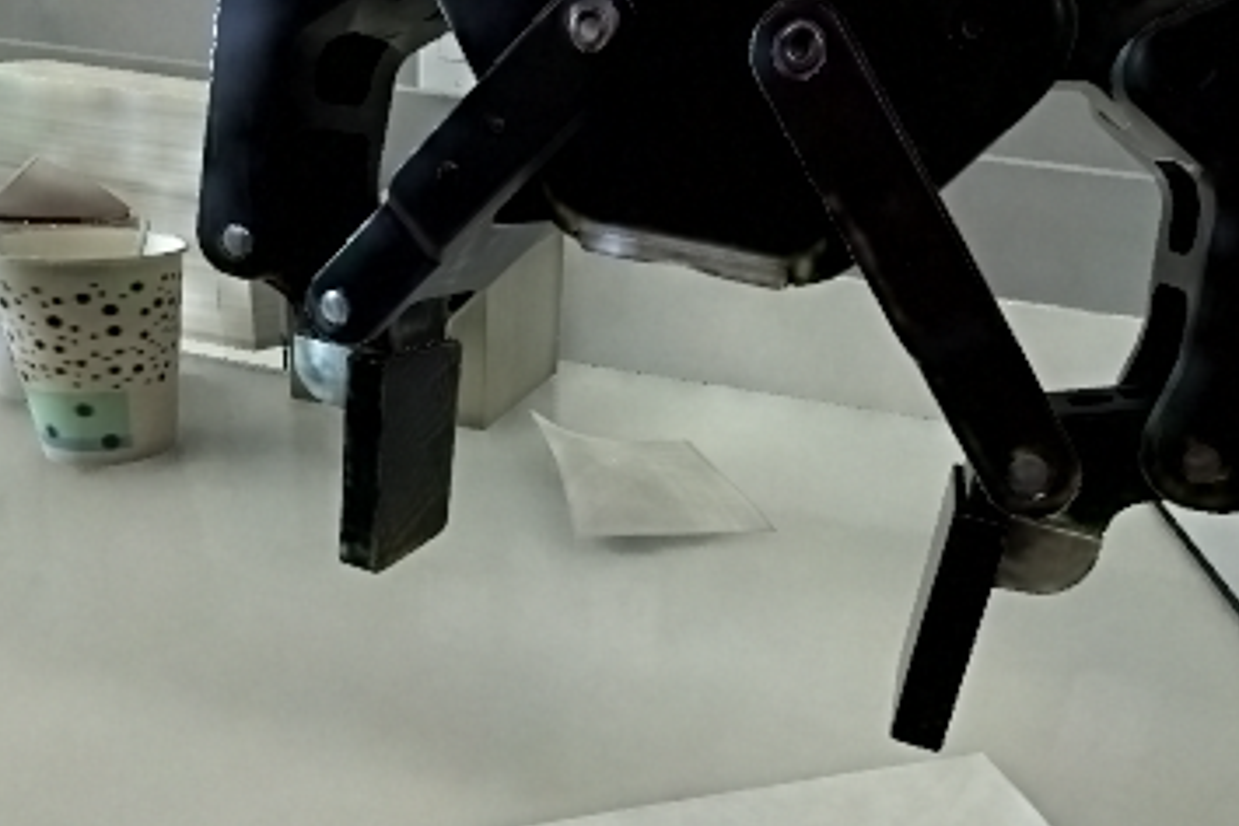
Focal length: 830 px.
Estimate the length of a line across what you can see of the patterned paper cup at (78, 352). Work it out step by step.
True size ≈ 13.2 cm
Opposite edges: (78, 228), (78, 465)
Apparent size = 465 − 228 = 237 px
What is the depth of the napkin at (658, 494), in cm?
46.6
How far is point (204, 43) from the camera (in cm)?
67.6
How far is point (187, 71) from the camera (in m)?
0.69
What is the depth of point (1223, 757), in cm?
31.8
